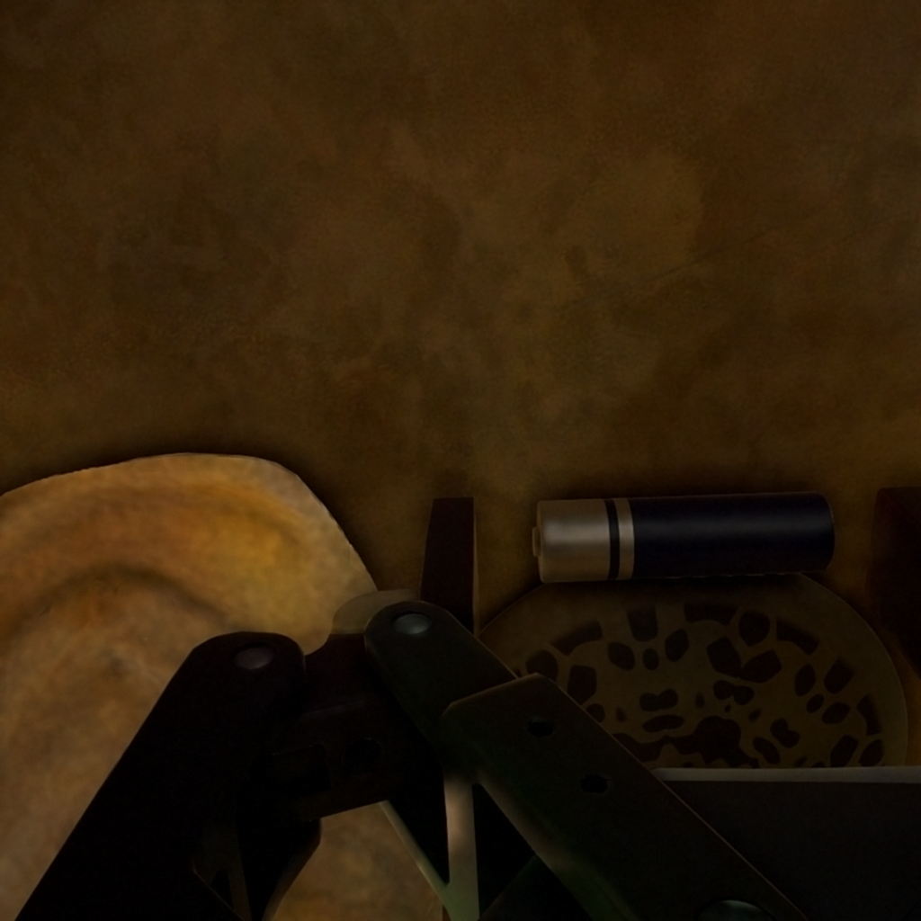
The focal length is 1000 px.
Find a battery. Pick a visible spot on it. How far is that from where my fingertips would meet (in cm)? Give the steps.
Where the fingertips would meet: pixel (665, 529), depth ≈ 17.1 cm
Battery: pixel (663, 531), depth ≈ 16.7 cm
Forward = object depth - fingertip depth = 16.7 - 17.1 = -0.4 cm
Right of the fingertips ≈ -0.1 cm
Down from the fingertips ≈ 0.0 cm
Total distance = √(forward² + right² + down²) = √((-0.4)² + (-0.1)² + 0.0²) = 0.4 cm
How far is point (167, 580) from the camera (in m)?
0.18
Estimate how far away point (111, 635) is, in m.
0.17
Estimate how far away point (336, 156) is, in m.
0.16
